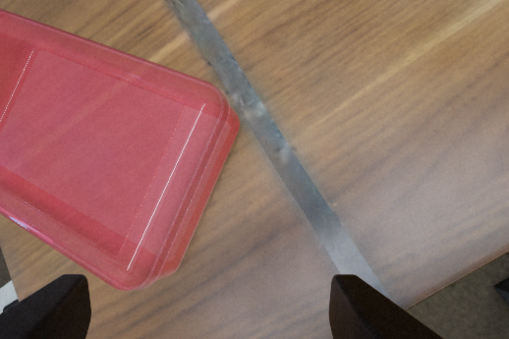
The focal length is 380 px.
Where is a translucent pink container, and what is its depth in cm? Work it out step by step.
Location: (76, 137)
Edge pixels: (31, 233), (120, 50)
Size in pixels = √((120 − 31)² + (233 − 50)²) = 203 px
Actual size ≈ 11.6 cm
Distance from the camera = focal length × actual size / size in pixels = 380 × 11.6 / 203 = 21.7 cm
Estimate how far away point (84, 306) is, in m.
0.070
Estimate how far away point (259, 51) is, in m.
0.258
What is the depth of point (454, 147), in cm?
21.0
